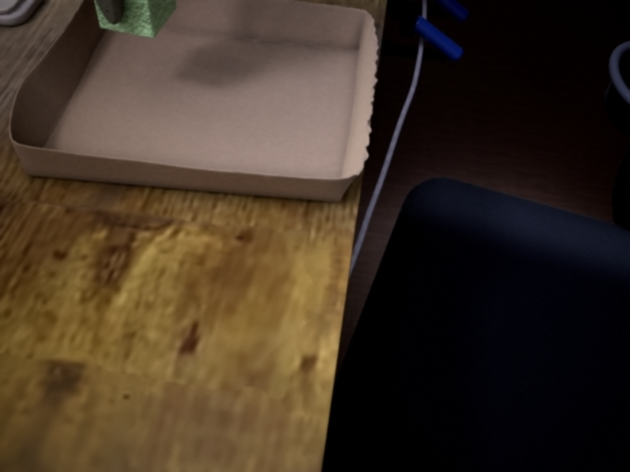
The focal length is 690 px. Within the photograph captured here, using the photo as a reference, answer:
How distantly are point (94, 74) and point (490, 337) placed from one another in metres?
0.328

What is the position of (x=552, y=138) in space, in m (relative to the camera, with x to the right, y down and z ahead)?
(0.459, -0.188, 1.337)

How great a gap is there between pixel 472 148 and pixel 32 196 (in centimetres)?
104.1

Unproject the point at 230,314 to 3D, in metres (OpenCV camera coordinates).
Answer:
(-0.041, 0.038, 0.339)

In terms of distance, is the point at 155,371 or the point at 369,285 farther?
the point at 369,285

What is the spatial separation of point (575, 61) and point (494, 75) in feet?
0.644

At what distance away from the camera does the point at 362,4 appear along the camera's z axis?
51.8cm

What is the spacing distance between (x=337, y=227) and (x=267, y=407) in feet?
0.366

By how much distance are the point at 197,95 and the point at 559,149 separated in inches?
40.75

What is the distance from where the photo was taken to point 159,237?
367 mm

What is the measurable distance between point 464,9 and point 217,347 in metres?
0.413

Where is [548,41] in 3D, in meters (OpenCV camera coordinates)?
(0.520, -0.433, 1.543)

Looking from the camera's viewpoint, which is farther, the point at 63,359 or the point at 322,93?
the point at 322,93

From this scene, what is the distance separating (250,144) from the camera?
0.412 meters

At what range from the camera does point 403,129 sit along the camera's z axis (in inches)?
52.56

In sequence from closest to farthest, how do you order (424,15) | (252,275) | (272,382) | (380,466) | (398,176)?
(272,382), (252,275), (380,466), (424,15), (398,176)

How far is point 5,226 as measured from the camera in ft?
1.205

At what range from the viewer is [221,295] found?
0.346 metres

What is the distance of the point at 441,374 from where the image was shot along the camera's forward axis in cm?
48.1

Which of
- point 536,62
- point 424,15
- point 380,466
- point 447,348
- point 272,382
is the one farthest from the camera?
point 536,62

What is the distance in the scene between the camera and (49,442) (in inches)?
11.57

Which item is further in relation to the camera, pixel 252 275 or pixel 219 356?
pixel 252 275

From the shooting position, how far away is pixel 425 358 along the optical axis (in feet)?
1.605
